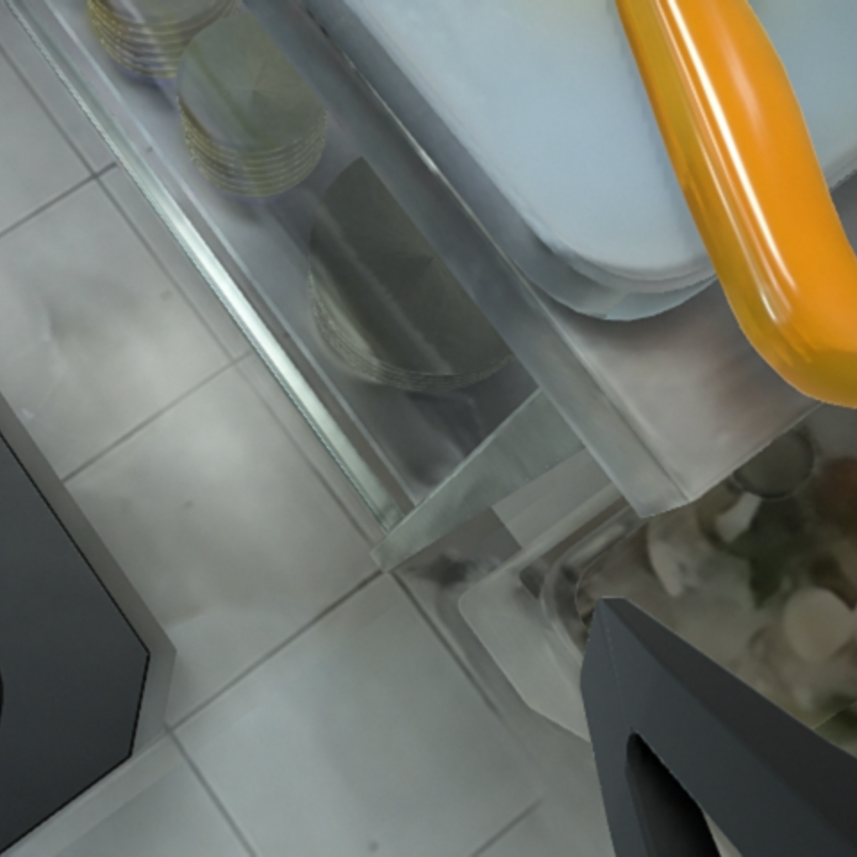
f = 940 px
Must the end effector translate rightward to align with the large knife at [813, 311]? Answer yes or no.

yes

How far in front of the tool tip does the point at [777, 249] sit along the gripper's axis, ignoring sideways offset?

around 4.8 inches

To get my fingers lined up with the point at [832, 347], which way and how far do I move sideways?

right: 4.8 inches

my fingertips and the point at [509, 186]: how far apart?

around 6.9 inches

